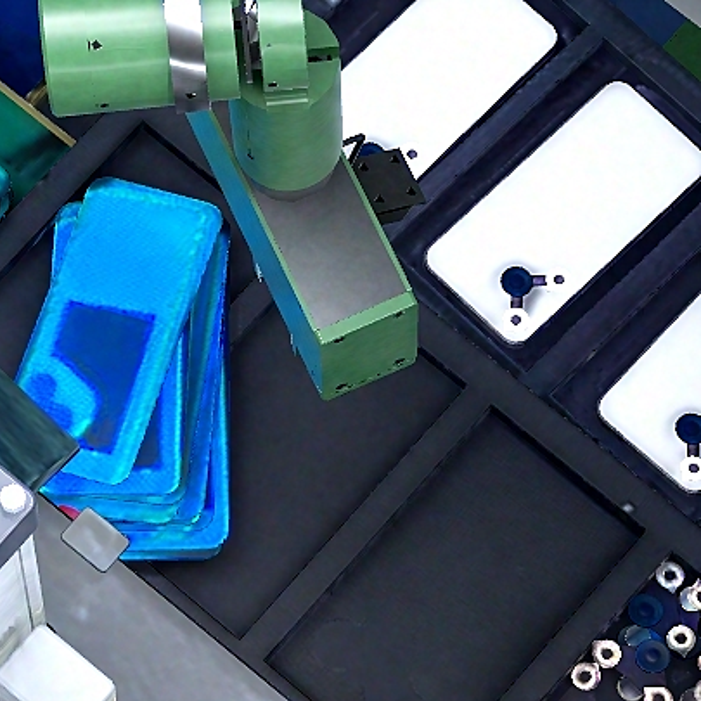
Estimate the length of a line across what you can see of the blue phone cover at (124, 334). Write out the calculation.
True span ≈ 7.3 cm
Opposite edges: (43, 304), (174, 352)
Apparent span = √((174 − 43)² + (352 − 304)²) = 140 px
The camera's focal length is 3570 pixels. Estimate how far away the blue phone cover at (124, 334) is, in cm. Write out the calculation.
Depth = focal length × true span ÷ apparent span = 3570 × 7.3 ÷ 140 = 186.2 cm
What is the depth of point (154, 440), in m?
1.773
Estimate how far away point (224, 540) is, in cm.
176.4
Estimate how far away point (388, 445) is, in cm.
180.1
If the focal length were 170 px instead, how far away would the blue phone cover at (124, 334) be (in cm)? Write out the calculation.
Depth = focal length × true span ÷ apparent span = 170 × 7.3 ÷ 140 = 8.9 cm
